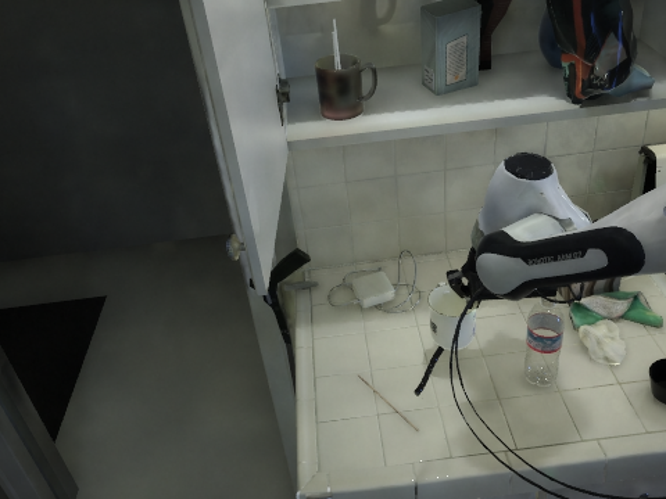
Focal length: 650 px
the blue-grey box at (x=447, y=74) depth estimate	1.127 m
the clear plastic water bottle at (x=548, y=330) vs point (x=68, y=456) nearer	the clear plastic water bottle at (x=548, y=330)
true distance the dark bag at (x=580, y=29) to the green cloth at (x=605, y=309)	0.596 m
